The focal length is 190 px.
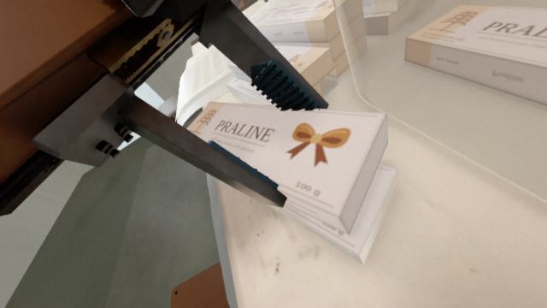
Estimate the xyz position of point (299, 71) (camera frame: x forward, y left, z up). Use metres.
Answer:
(0.173, -0.024, 0.076)

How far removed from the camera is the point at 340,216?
6.7 cm

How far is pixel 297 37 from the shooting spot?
211mm

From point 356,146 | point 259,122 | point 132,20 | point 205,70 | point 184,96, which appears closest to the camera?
point 132,20

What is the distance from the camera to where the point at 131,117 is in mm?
62

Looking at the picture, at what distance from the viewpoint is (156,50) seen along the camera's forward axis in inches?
2.96

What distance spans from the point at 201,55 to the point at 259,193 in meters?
0.606

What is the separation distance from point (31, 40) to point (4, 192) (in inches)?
1.92

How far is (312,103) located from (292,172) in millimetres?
43

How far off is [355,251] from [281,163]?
2.15 inches

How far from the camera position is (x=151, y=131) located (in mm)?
64

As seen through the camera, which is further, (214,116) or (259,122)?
(214,116)

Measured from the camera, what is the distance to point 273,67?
9.6 centimetres

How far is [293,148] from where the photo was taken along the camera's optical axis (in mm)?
97

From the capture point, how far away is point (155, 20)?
64mm

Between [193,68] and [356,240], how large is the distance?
54.6 cm

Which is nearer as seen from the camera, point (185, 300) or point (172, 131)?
point (172, 131)

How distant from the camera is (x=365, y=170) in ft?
0.257

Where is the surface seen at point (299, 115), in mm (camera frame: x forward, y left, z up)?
(110, -15, 22)

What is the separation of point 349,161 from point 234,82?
0.248 metres

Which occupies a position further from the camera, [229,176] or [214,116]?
[214,116]

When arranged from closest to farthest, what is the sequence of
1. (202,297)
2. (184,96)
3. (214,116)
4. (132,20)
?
1. (132,20)
2. (214,116)
3. (184,96)
4. (202,297)

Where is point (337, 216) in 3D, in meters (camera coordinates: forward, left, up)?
(0.067, -0.023, -0.022)
